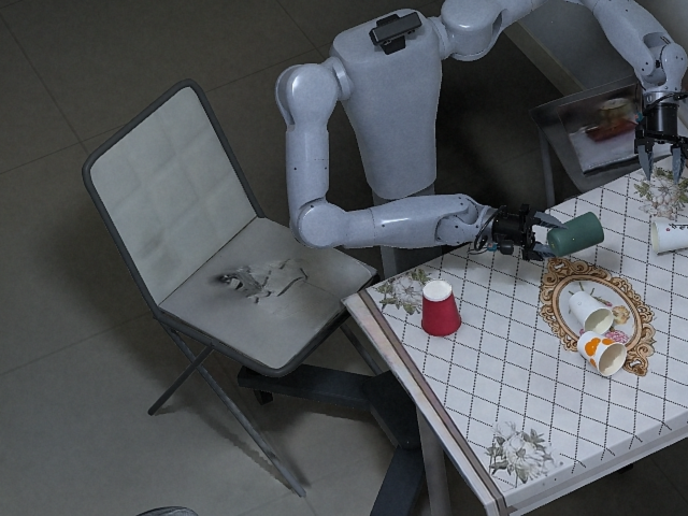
Q1. I need the actual distance from the red paper cup at (x=438, y=298) to the dark green cup at (x=586, y=232), not the on-screen one. Answer in centimetres. Round it. Say it as you would aloud.
A1. Thirty-five centimetres.

Q2. what depth is the red paper cup at (x=438, y=298) at
Answer in centimetres. Round it. Say it as you would aloud.
A2. Four hundred fifty-five centimetres.

Q3. What distance is the white paper cup at (x=596, y=323) from the camera at? Answer in centimetres. Round it. Say it as you would aloud.
A3. Four hundred fifty-seven centimetres.

Q4. I need the actual distance from the spot at pixel (x=474, y=257) to the white paper cup at (x=596, y=323), not the on-screen one. Answer in centimetres. Round it. Say it as you would aloud.
A4. Thirty-five centimetres.

Q5. How much distance separates the camera from the spot at pixel (x=575, y=259)? Answer in centimetres. Round it. Say it as you would aloud.
A5. Four hundred seventy-two centimetres.

